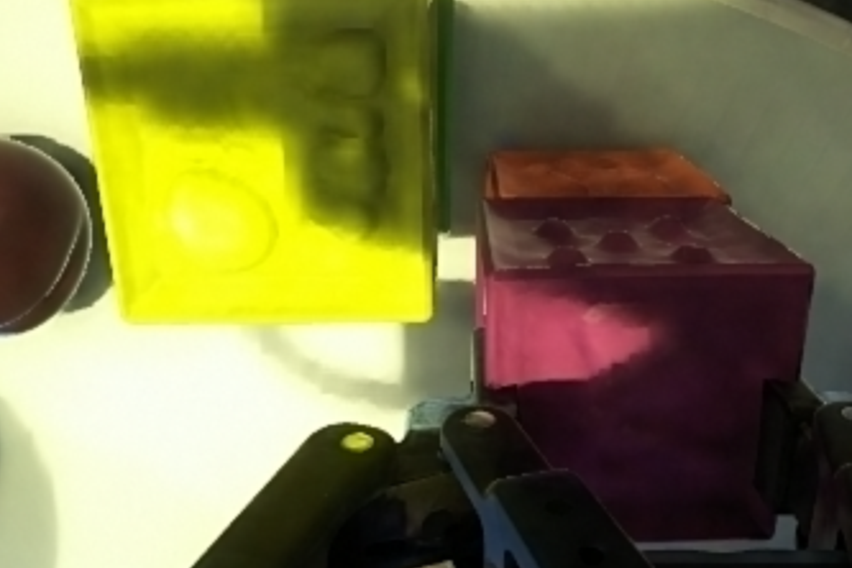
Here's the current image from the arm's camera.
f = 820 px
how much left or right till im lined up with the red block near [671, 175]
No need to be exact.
1 inch to the right, approximately.
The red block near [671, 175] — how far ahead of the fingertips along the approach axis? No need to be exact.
Around 2 inches forward.
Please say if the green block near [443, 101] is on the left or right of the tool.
That's left.
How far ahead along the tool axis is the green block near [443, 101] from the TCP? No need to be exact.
1 inch forward.
